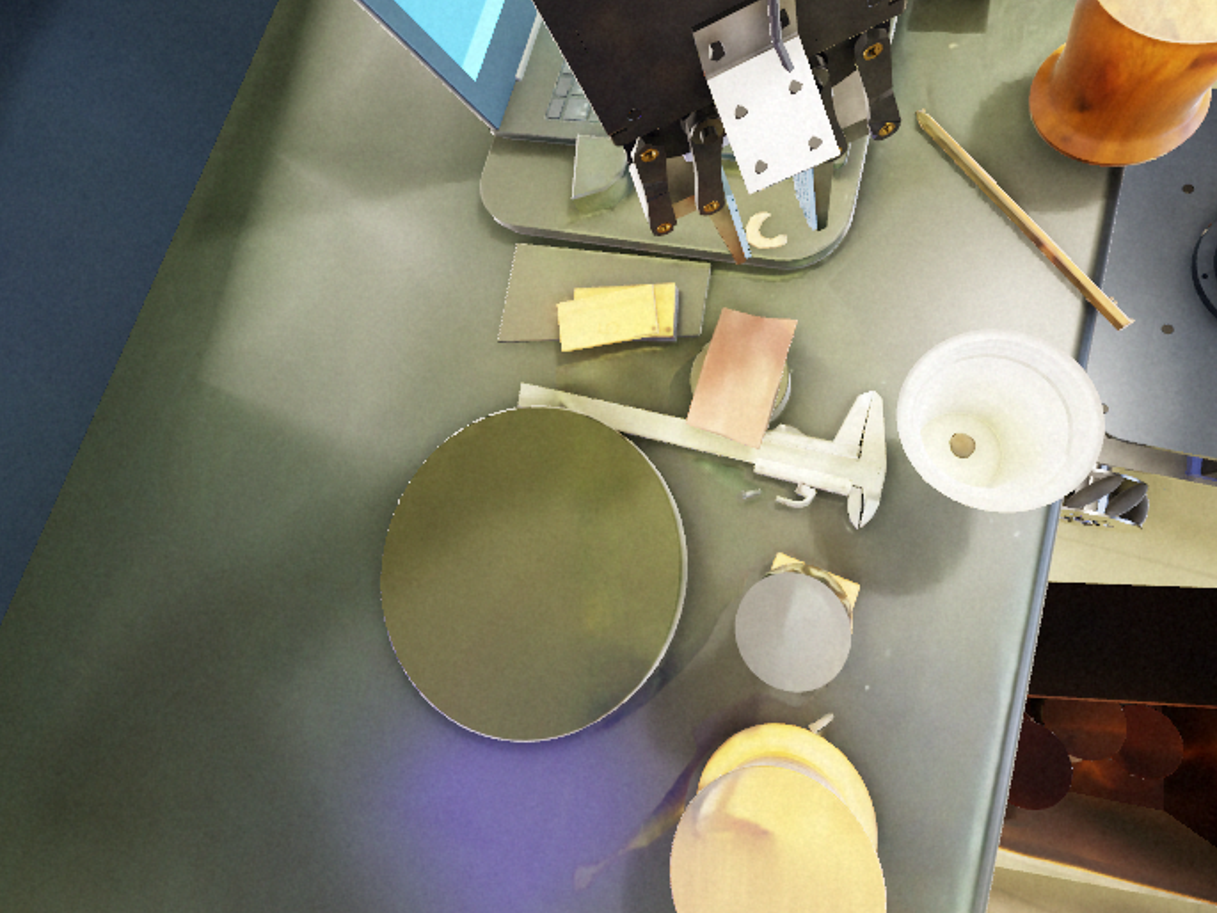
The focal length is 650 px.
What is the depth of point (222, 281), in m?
0.532
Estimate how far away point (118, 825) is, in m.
0.438
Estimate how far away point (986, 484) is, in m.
0.351
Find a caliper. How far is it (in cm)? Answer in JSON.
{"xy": [791, 453], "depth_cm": 37.9}
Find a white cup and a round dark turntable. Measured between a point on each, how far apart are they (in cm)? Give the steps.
White cup: at (1024, 444), depth: about 32.2 cm
Round dark turntable: at (551, 631), depth: about 37.5 cm
Difference across the image: about 26.5 cm
Depth difference = 37.5 - 32.2 = 5.3 cm
Distance = sqrt(difference across the image^2 + depth difference^2) = sqrt(26.5^2 + 5.3^2) = 27.0 cm
